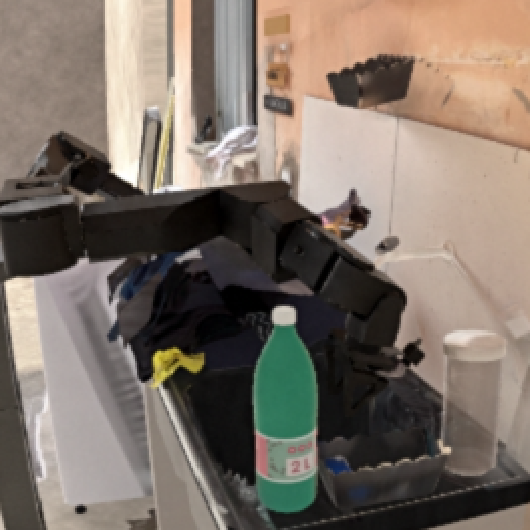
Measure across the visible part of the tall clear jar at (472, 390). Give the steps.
True size ≈ 22.4 cm
Opposite edges: (471, 475), (474, 330)
Size in the image = √((474 − 471)² + (475 − 330)²) = 145 px
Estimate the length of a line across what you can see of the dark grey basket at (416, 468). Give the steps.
True size ≈ 18.9 cm
Opposite edges: (320, 476), (449, 455)
Size in the image = √((449 − 320)² + (476 − 455)²) = 131 px
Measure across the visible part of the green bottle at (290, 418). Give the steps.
True size ≈ 8.5 cm
Opposite edges: (253, 418), (316, 418)
Size in the image = 316 − 253 = 63 px
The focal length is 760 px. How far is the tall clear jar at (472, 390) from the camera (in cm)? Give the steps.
Depth = focal length × true size ÷ size in the image = 760 × 22.4 ÷ 145 = 117.4 cm
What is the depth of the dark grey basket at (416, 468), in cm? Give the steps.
Depth = focal length × true size ÷ size in the image = 760 × 18.9 ÷ 131 = 109.6 cm
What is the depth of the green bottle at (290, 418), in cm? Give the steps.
Depth = focal length × true size ÷ size in the image = 760 × 8.5 ÷ 63 = 102.5 cm
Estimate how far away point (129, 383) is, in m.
2.39
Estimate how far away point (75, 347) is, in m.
2.30
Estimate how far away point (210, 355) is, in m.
1.54
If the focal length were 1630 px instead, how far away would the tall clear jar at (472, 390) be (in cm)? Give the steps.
Depth = focal length × true size ÷ size in the image = 1630 × 22.4 ÷ 145 = 251.8 cm
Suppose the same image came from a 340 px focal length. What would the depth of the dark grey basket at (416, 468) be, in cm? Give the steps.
Depth = focal length × true size ÷ size in the image = 340 × 18.9 ÷ 131 = 49.1 cm
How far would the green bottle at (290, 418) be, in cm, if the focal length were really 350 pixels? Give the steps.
Depth = focal length × true size ÷ size in the image = 350 × 8.5 ÷ 63 = 47.2 cm
